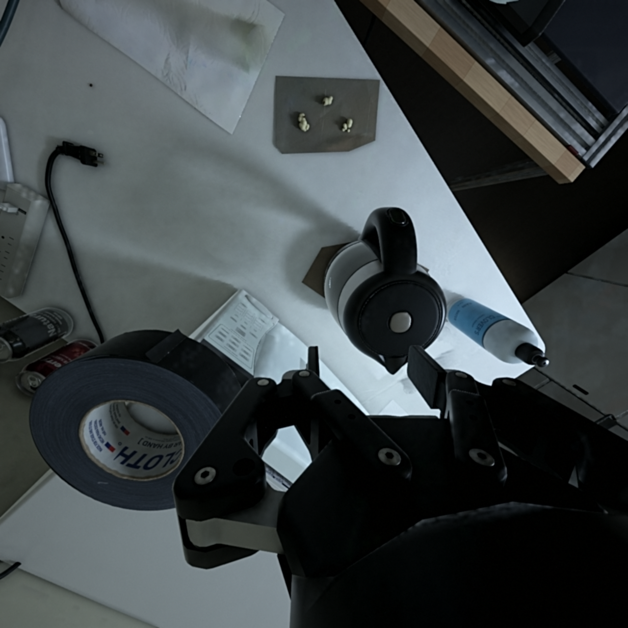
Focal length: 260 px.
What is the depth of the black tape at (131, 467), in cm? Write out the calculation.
Physical size: about 15.7 cm
Edges: (81, 493), (170, 331)
Apparent size = sqrt((170 - 81)^2 + (493 - 331)^2) = 185 px
Distance from the camera = focal length * physical size / apparent size = 260 * 15.7 / 185 = 22.1 cm
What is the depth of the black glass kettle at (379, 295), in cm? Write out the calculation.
Physical size: about 13.3 cm
Edges: (340, 327), (419, 264)
Apparent size = sqrt((419 - 340)^2 + (327 - 264)^2) = 101 px
Distance from the camera = focal length * physical size / apparent size = 260 * 13.3 / 101 = 34.2 cm
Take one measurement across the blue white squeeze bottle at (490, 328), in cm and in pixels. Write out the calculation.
Physical size: about 6.6 cm
Edges: (481, 347), (499, 313)
Apparent size = sqrt((499 - 481)^2 + (347 - 313)^2) = 38 px
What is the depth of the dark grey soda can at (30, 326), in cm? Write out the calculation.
Physical size: about 6.8 cm
Edges: (26, 314), (39, 349)
Apparent size = sqrt((39 - 26)^2 + (349 - 314)^2) = 37 px
Distance from the camera = focal length * physical size / apparent size = 260 * 6.8 / 37 = 47.8 cm
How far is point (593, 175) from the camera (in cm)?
113.3
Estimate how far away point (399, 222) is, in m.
0.296
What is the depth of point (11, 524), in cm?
30.6
